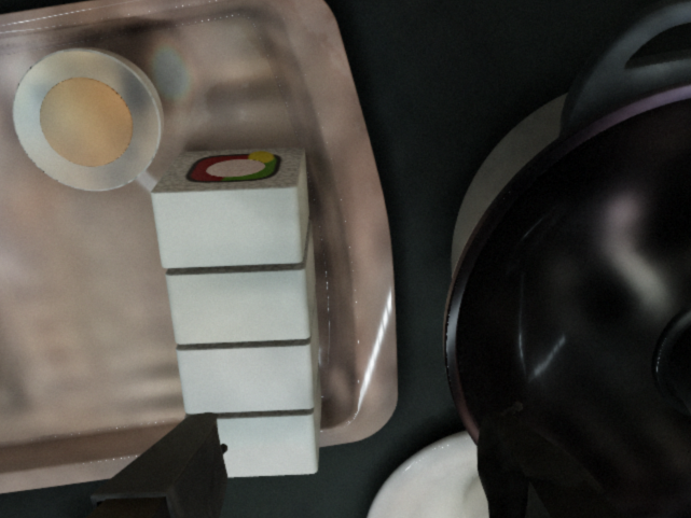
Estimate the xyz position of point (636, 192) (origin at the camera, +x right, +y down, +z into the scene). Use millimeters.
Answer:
(60, -14, 152)

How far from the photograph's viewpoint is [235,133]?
8.52 inches

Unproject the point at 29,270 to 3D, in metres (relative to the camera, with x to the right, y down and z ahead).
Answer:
(-0.099, 0.004, 0.235)

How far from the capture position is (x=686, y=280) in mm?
159

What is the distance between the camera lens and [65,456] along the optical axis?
25.6 cm

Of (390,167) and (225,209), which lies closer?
(225,209)

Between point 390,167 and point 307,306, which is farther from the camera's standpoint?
point 390,167

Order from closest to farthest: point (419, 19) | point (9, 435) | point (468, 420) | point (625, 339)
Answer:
point (625, 339), point (468, 420), point (419, 19), point (9, 435)

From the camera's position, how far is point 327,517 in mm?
279

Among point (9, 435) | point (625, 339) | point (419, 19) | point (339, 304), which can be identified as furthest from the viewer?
point (9, 435)

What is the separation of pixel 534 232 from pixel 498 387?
0.04 m

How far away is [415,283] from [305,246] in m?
0.05

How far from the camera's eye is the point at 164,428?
0.845ft

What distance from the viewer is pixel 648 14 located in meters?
0.16

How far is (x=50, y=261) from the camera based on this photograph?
0.23m

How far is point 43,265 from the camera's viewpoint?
23.4cm

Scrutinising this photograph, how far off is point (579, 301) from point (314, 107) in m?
0.09

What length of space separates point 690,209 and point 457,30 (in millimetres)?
86

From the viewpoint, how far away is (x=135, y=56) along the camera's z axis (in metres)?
0.21

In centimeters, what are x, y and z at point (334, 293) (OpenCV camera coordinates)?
(-0.3, 1.1, 23.7)

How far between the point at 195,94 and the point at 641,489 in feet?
0.52

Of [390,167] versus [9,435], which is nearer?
[390,167]

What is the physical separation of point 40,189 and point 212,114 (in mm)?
58
